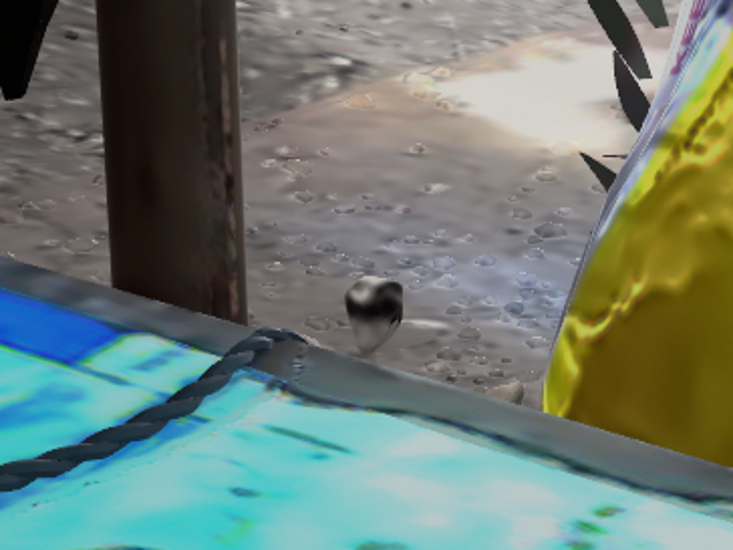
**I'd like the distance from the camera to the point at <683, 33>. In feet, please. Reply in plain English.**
The point at <683, 33> sits 5 ft from the camera.

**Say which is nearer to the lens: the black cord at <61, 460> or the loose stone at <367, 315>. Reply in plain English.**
For the black cord at <61, 460> versus the loose stone at <367, 315>, closer to the camera is the black cord.

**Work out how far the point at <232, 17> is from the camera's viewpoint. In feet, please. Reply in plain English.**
As far as I can tell, the point at <232, 17> is 5 ft from the camera.

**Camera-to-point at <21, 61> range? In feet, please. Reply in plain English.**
The point at <21, 61> has a depth from the camera of 5 ft.

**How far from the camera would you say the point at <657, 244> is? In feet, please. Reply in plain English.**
The point at <657, 244> has a depth from the camera of 5 ft.

